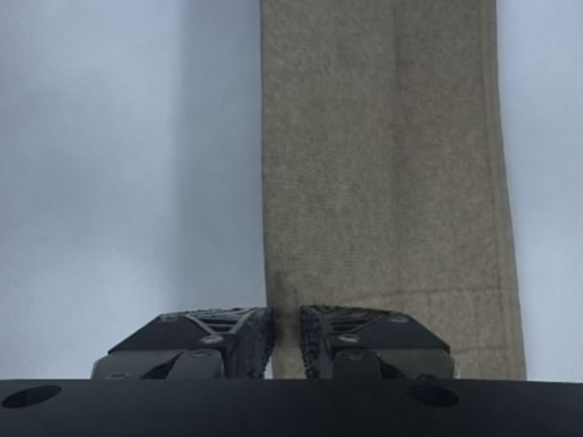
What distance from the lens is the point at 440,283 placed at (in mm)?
223

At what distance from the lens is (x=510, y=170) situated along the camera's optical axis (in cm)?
24.2

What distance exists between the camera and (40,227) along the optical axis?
0.691 ft

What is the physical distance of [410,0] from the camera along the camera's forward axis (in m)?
0.232

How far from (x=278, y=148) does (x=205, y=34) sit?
104mm

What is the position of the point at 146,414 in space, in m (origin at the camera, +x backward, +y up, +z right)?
(-0.021, -0.011, -0.008)

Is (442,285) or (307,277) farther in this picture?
(442,285)

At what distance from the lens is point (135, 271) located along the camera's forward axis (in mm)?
215

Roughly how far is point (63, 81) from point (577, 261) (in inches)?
13.09

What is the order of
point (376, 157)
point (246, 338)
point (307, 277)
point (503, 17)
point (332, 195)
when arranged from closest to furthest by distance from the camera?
point (246, 338), point (307, 277), point (332, 195), point (376, 157), point (503, 17)

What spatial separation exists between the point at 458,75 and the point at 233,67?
0.139m

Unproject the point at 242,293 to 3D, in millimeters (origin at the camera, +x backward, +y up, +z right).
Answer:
(-221, -43, -28)

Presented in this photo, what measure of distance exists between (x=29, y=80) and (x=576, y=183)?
33.9 cm

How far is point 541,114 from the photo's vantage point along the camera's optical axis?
0.809 ft

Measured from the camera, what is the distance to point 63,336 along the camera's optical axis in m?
0.210

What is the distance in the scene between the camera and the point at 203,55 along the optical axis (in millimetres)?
224

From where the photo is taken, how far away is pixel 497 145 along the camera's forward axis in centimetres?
23.7

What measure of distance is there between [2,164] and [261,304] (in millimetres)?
161

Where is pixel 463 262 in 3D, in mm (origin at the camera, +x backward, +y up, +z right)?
(-226, -27, 103)

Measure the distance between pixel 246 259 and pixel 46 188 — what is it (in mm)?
116

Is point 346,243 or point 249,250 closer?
point 346,243

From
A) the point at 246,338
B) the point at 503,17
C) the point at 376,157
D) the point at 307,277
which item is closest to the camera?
the point at 246,338

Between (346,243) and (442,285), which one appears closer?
(346,243)
